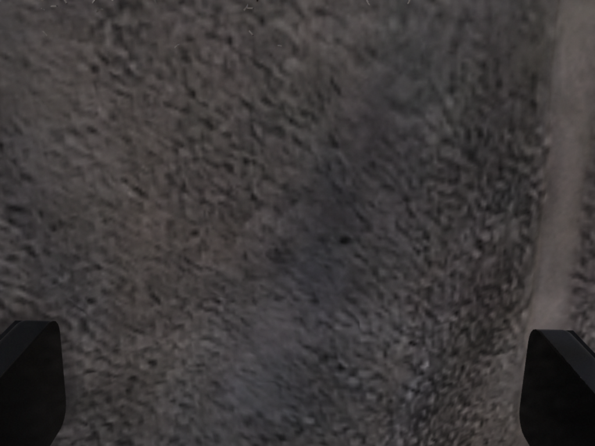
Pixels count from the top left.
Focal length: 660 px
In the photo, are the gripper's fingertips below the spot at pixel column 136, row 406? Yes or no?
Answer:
no
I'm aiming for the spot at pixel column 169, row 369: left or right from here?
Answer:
left
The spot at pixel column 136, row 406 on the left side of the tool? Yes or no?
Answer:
yes
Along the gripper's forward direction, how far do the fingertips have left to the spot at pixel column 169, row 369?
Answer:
~0.008 metres
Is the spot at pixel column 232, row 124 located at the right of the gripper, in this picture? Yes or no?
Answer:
no
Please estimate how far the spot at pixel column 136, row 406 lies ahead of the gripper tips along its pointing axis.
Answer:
~0.006 metres
